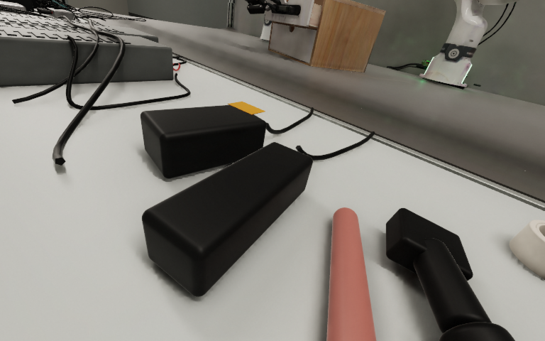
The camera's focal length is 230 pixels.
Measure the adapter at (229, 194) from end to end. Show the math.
Actual span ~ 10.2 cm
Endpoints: (160, 267), (279, 143)
Span in the image = sqrt((279 - 160)**2 + (267 - 143)**2) = 172 px
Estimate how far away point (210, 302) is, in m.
0.097
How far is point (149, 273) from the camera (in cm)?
10.4
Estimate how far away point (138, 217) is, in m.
0.129
